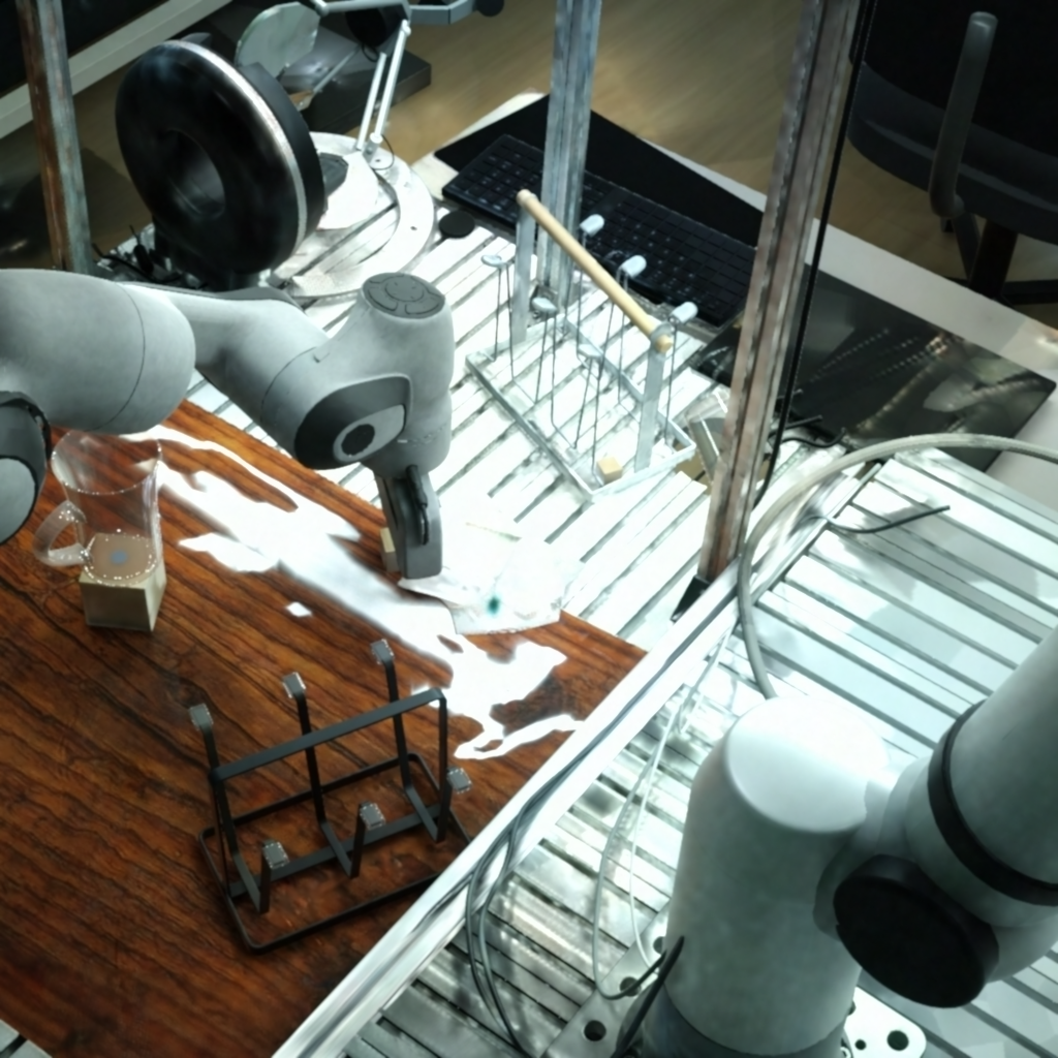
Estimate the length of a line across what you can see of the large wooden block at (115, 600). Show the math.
Physical span ≈ 7.5 cm
Edge pixels: (83, 606), (162, 593)
Span in the image = sqrt((162 - 83)^2 + (606 - 593)^2) = 80 px
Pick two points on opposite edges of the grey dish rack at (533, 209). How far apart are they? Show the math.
Physical span ≈ 26.4 cm
Edge pixels: (514, 263), (691, 457)
Span in the image = sqrt((691 - 514)^2 + (457 - 263)^2) = 263 px
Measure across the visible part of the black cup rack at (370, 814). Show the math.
Physical span ≈ 20.0 cm
Edge pixels: (288, 674), (372, 910)
Span in the image = sqrt((372 - 288)^2 + (910 - 674)^2) = 251 px
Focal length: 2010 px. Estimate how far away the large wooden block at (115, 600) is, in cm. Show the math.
Distance = focal length * physical span / span in the image = 2010 * 7.5 / 80 = 188.4 cm
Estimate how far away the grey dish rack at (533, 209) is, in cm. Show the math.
Distance = focal length * physical span / span in the image = 2010 * 26.4 / 263 = 201.8 cm
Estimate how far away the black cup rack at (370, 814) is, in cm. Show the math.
Distance = focal length * physical span / span in the image = 2010 * 20.0 / 251 = 160.2 cm
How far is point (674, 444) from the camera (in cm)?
202.5
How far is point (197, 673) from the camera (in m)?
1.775
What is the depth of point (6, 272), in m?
1.366
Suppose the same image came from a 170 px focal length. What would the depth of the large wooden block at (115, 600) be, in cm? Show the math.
Distance = focal length * physical span / span in the image = 170 * 7.5 / 80 = 15.9 cm
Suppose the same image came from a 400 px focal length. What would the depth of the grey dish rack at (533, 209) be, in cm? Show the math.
Distance = focal length * physical span / span in the image = 400 * 26.4 / 263 = 40.2 cm
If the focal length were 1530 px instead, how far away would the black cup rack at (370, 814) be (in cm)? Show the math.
Distance = focal length * physical span / span in the image = 1530 * 20.0 / 251 = 121.9 cm
